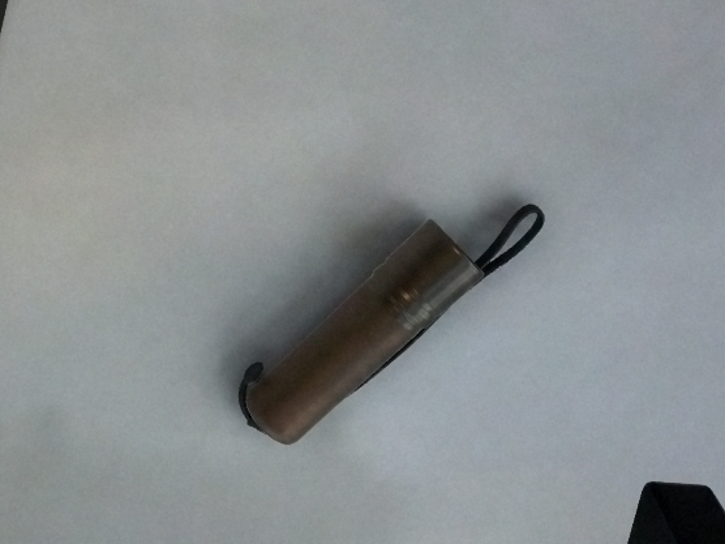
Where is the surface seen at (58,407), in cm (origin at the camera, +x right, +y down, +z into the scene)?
(-11.2, 5.0, 28.8)

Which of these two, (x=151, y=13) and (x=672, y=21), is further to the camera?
(x=672, y=21)

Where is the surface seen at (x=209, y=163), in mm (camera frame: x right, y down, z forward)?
(-52, -36, 269)

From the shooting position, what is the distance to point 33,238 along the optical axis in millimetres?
269

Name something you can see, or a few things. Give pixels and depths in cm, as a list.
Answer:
- flashlight (296, 406): 27.1 cm

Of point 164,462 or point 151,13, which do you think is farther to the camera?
point 164,462

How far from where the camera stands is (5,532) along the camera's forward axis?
300 mm

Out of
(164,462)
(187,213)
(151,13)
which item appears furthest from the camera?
(164,462)

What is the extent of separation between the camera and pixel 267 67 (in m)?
0.263

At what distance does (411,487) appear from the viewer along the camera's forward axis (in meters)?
0.316

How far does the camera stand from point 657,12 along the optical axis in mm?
275

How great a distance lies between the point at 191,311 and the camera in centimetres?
28.4

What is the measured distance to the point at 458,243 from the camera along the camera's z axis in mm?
289

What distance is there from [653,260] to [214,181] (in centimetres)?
16.0

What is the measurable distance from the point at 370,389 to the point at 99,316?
0.103 metres

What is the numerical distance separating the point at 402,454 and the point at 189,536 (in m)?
0.090

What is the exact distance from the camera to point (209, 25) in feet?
0.842

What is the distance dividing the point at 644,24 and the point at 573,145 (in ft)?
0.146
